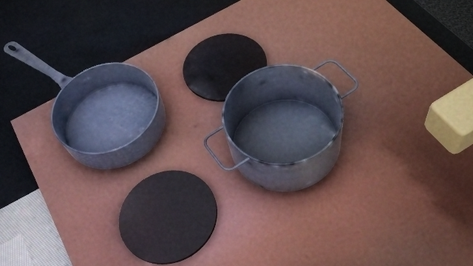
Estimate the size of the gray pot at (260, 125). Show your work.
Physical size ≈ 12.8 cm
Opposite edges: (254, 183), (309, 68)
Size in pixels = √((309 - 254)² + (183 - 68)²) = 127 px
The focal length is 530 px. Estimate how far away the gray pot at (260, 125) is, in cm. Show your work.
Distance = focal length · physical size / size in pixels = 530 · 12.8 / 127 = 53.4 cm
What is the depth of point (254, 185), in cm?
53.8
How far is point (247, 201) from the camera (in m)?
0.53
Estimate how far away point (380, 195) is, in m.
0.52
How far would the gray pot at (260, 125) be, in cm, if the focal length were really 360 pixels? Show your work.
Distance = focal length · physical size / size in pixels = 360 · 12.8 / 127 = 36.3 cm
